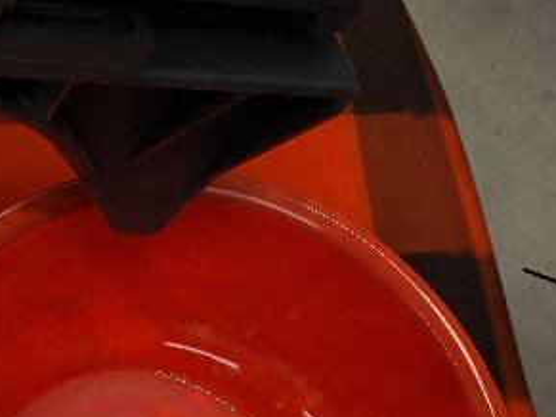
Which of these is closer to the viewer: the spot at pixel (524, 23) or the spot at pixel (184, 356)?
the spot at pixel (184, 356)

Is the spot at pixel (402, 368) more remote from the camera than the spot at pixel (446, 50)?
no

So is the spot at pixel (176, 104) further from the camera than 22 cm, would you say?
yes

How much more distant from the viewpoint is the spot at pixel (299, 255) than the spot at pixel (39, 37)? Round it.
14 cm

